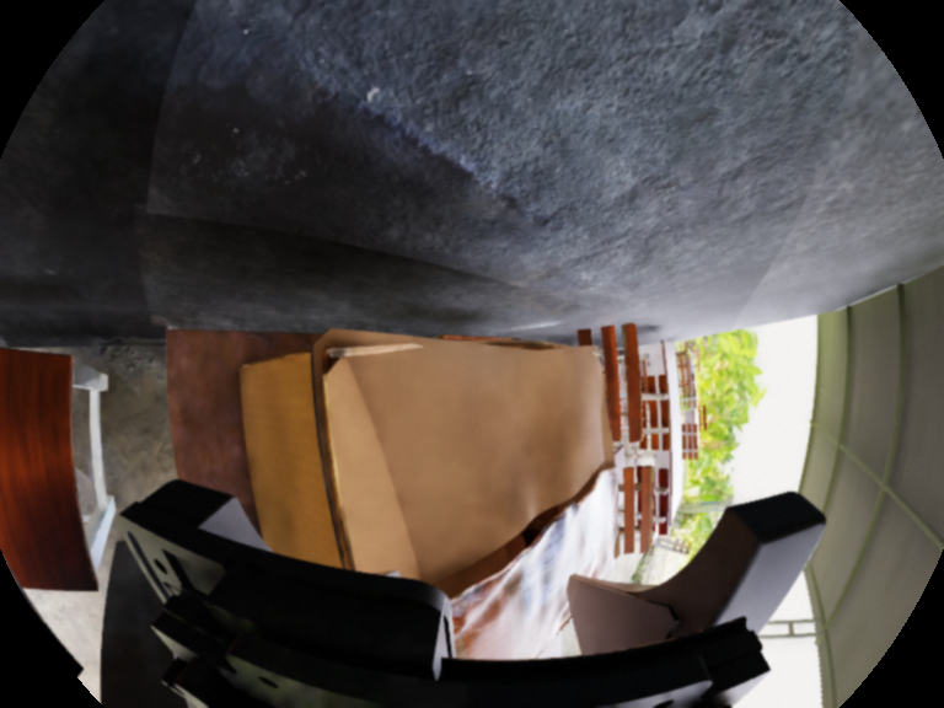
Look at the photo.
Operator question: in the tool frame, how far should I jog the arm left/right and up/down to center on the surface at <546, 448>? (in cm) It's 5.3 centimeters right and 2.5 centimeters down.
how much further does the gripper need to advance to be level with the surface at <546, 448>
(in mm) Roughly 183 millimeters ahead of the tips.
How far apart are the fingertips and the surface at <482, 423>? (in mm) 127 millimeters in a straight line.
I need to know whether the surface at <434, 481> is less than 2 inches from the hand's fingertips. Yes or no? no
